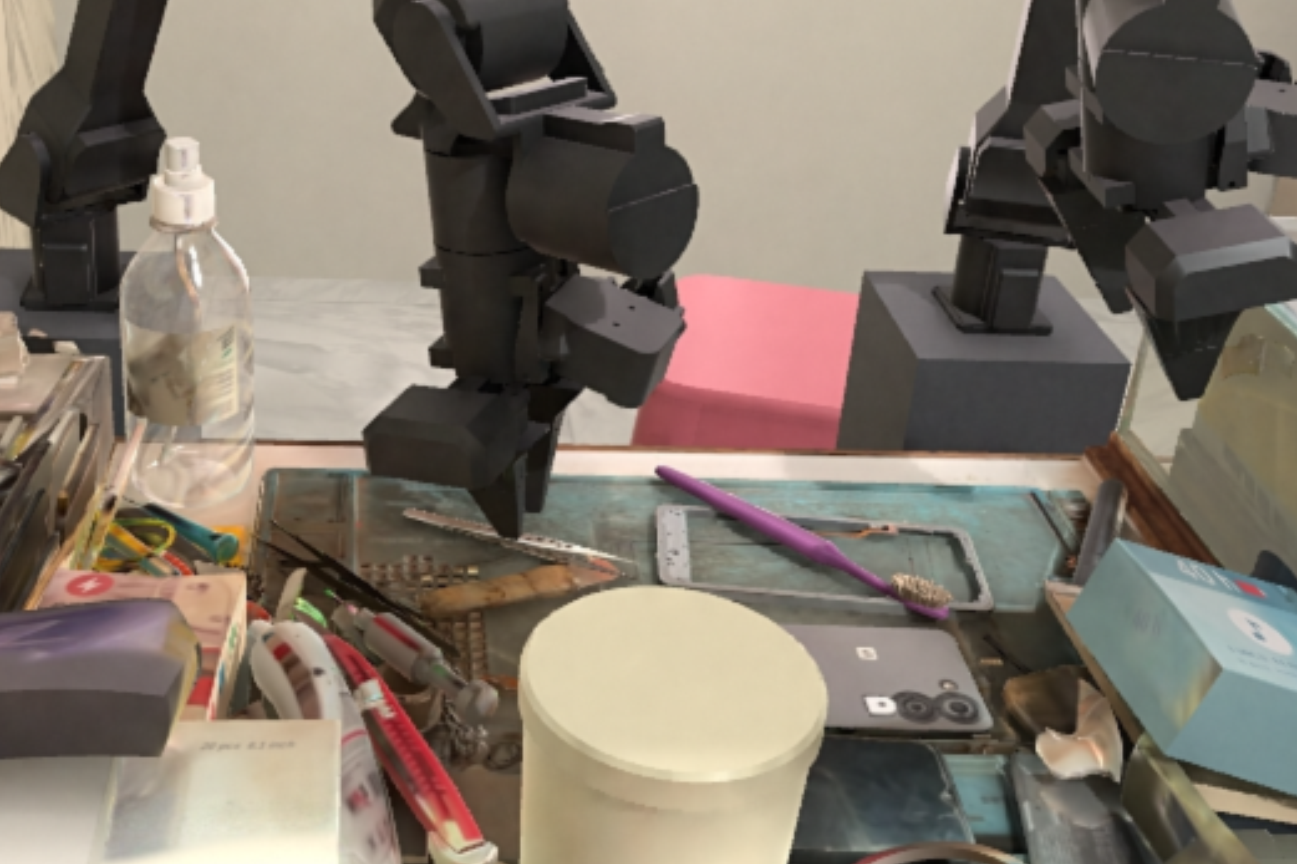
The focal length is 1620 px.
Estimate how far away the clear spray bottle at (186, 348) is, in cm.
86.6
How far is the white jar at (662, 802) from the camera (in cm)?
51.5
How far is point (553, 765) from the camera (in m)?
0.502
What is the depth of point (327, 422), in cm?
248.7
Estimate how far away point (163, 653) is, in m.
0.563
